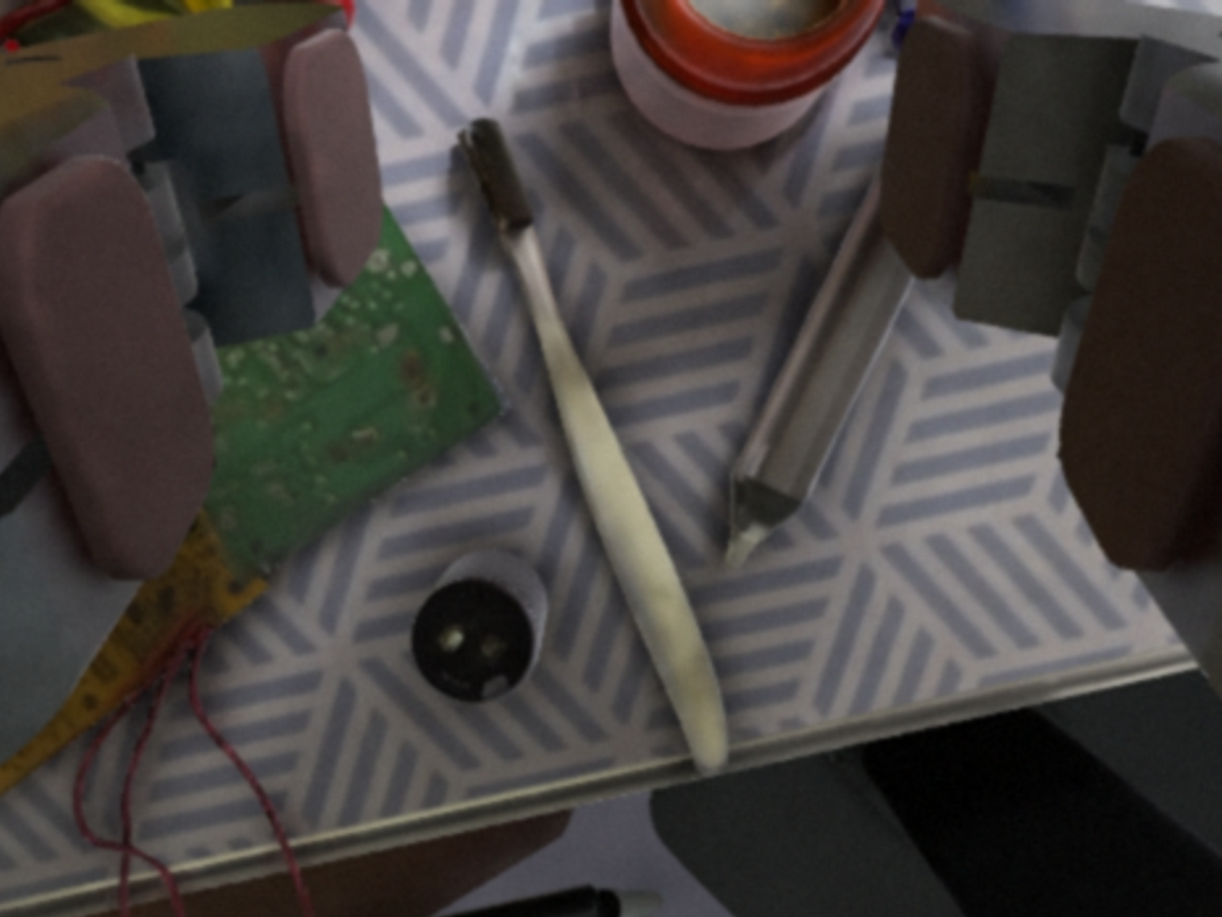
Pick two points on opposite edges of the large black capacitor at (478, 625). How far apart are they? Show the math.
Physical size ~ 3.3 cm
Opposite edges: (415, 613), (541, 638)
Size in pixels = sqrt((541 - 415)**2 + (638 - 613)**2) = 128 px
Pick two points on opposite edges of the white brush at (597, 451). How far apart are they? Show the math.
Physical size ~ 19.6 cm
Opposite edges: (468, 123), (722, 767)
Size in pixels = sqrt((722 - 468)**2 + (767 - 123)**2) = 692 px
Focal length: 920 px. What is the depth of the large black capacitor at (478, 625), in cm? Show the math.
Distance = focal length * physical size / size in pixels = 920 * 3.3 / 128 = 23.7 cm
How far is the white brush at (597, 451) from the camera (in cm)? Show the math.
Distance = focal length * physical size / size in pixels = 920 * 19.6 / 692 = 26.1 cm
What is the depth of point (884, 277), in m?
0.247
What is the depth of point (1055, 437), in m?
0.275
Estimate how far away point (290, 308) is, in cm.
11.5
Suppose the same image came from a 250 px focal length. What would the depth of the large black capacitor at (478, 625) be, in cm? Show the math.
Distance = focal length * physical size / size in pixels = 250 * 3.3 / 128 = 6.4 cm
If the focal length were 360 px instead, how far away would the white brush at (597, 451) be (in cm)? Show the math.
Distance = focal length * physical size / size in pixels = 360 * 19.6 / 692 = 10.2 cm
